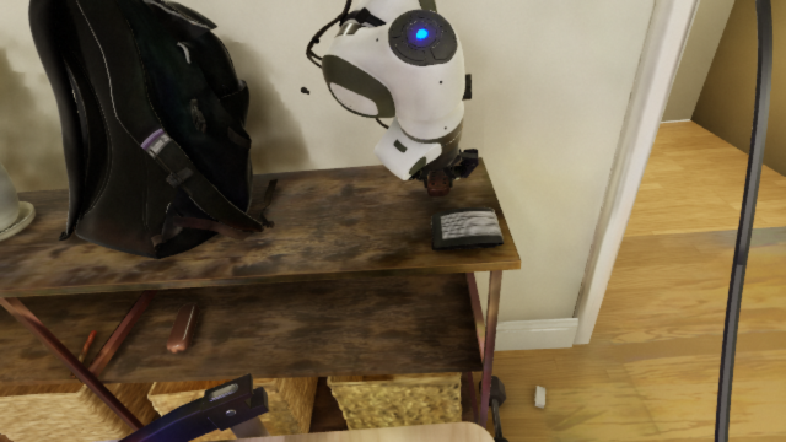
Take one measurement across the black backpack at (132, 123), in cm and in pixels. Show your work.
Physical size ≈ 31.7 cm
Endpoints: (61, 134), (247, 108)
Size in the image = √((247 - 61)² + (134 - 108)²) = 188 px
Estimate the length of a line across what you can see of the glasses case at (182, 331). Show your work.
Physical size ≈ 13.4 cm
Endpoints: (175, 353), (192, 303)
Size in the image = √((192 - 175)² + (353 - 303)²) = 53 px
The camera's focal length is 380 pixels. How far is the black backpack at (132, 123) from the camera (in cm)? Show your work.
Depth = focal length × physical size / size in the image = 380 × 31.7 / 188 = 64.1 cm
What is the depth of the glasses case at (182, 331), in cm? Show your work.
Depth = focal length × physical size / size in the image = 380 × 13.4 / 53 = 96.1 cm
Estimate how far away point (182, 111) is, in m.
0.630
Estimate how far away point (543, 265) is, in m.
1.095
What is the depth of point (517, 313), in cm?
121.4
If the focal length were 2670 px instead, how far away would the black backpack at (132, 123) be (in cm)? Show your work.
Depth = focal length × physical size / size in the image = 2670 × 31.7 / 188 = 450.2 cm
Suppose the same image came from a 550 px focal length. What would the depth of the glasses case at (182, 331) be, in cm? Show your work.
Depth = focal length × physical size / size in the image = 550 × 13.4 / 53 = 139.1 cm
